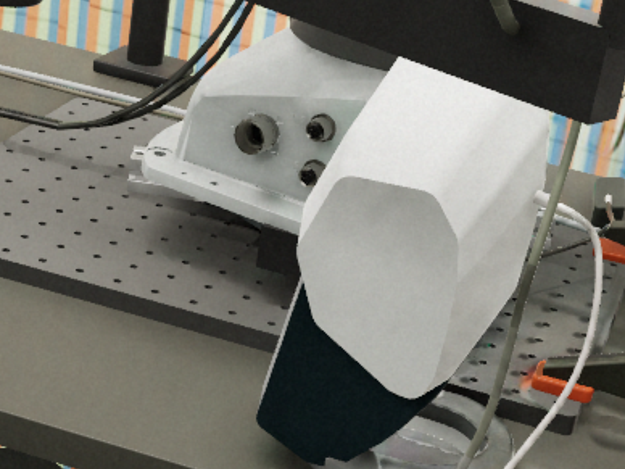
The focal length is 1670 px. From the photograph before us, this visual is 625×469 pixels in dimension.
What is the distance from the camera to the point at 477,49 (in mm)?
514

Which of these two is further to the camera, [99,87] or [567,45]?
[99,87]

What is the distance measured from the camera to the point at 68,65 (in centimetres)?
143.8

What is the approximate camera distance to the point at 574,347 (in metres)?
1.041

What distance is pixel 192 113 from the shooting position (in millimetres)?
1062

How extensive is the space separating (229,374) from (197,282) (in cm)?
9.6

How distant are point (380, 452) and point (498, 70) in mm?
433

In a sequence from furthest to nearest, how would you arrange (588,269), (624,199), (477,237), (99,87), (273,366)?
(99,87) > (624,199) > (588,269) > (273,366) > (477,237)

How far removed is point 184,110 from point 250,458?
0.525 meters

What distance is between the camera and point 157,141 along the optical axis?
3.631 feet

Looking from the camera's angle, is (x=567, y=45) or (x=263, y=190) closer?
(x=567, y=45)

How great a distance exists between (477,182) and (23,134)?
20.39 inches

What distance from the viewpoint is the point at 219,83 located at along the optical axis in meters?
1.053

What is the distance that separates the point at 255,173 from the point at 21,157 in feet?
0.740

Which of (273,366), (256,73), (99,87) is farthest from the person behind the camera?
(99,87)

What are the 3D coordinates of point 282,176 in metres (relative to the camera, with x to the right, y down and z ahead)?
(-0.019, -0.036, 1.042)

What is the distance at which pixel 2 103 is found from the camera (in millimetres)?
1327

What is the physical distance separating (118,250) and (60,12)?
106.7cm

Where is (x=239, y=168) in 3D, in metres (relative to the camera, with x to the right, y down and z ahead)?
(-0.046, -0.042, 1.056)

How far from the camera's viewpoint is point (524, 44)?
0.503 meters

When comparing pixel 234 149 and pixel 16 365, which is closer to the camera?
pixel 16 365

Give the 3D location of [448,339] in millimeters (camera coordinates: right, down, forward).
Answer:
(68, 52, 830)

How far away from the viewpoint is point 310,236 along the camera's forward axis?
834 millimetres
